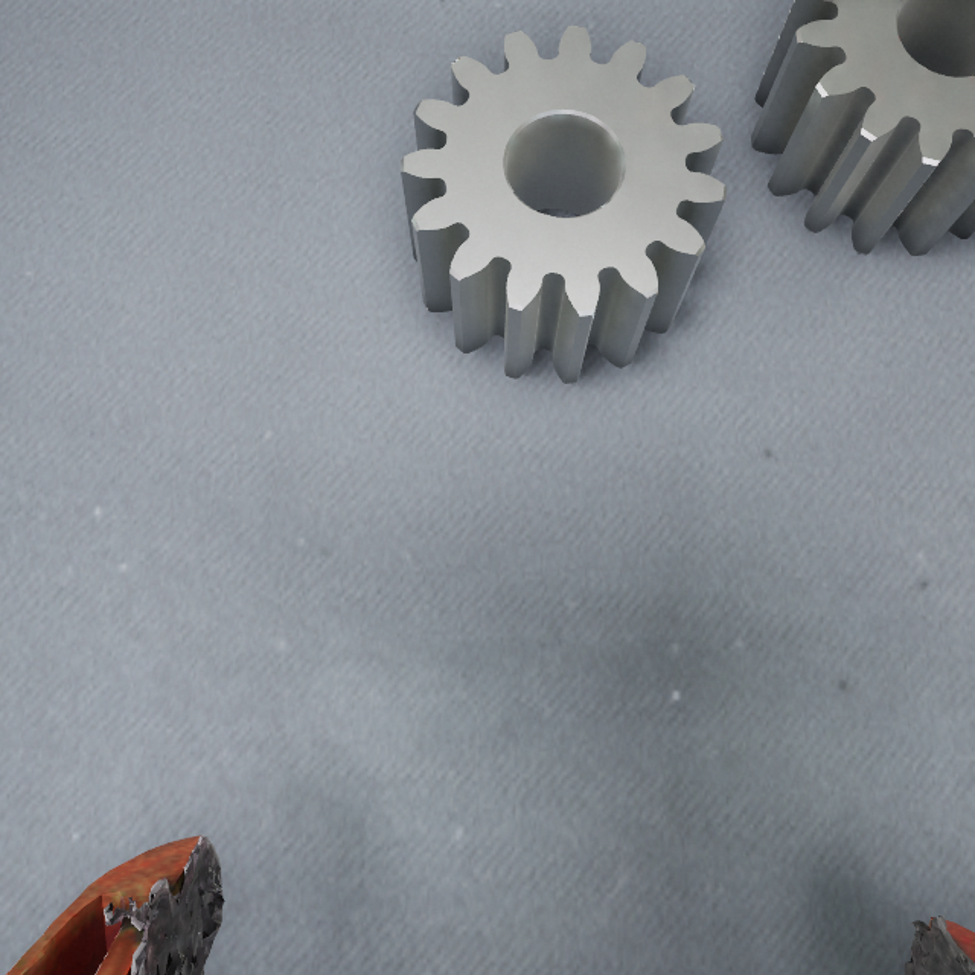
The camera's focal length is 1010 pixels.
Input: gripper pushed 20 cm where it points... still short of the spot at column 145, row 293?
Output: No
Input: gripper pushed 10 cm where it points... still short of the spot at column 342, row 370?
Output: No
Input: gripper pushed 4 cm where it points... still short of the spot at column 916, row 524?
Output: Yes
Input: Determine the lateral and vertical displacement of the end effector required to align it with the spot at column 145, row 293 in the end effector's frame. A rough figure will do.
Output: Left by 6 cm; up by 5 cm
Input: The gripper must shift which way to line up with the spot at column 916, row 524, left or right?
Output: Right
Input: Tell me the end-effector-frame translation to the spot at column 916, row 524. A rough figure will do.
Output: Right by 5 cm; up by 2 cm; forward by 6 cm
